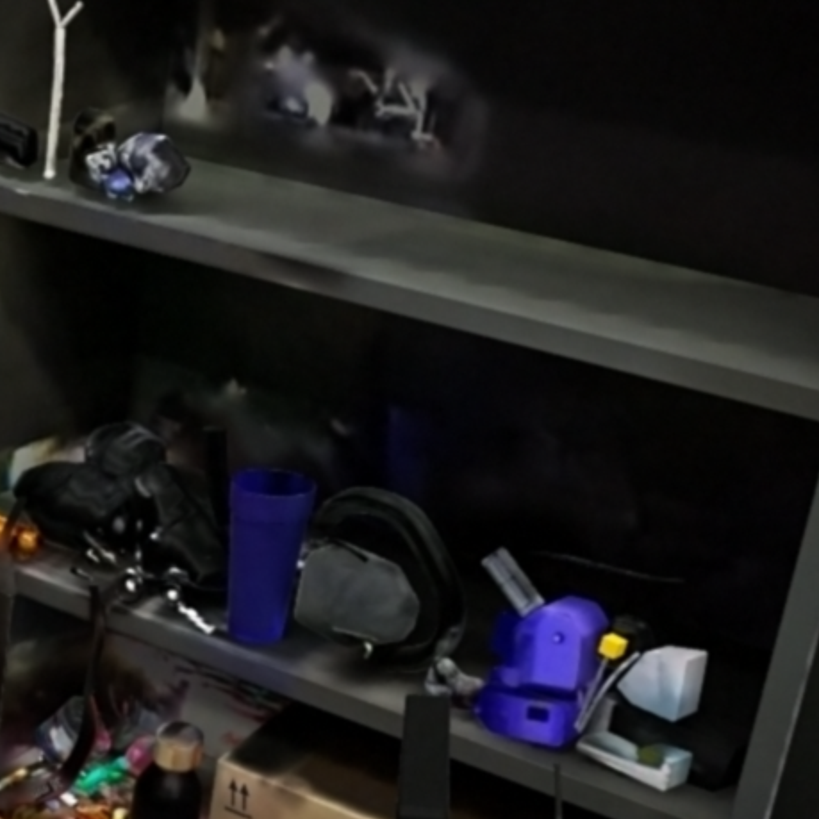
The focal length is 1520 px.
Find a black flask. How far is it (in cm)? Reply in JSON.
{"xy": [161, 784], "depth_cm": 158.2}
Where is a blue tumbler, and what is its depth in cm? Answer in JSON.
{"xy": [254, 579], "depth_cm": 145.0}
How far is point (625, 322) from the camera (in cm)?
129.1
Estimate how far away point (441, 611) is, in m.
1.399
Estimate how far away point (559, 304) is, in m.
1.323
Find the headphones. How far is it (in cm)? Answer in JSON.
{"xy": [366, 602], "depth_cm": 139.5}
